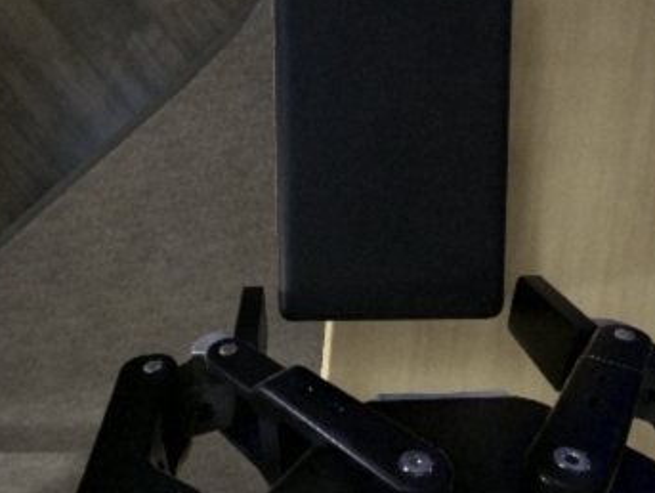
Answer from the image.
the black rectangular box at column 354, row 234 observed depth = 14.7 cm
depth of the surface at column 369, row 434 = 7.6 cm
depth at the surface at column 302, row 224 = 14.6 cm
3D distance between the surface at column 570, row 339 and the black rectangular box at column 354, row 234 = 6.8 cm
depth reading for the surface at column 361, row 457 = 7.2 cm
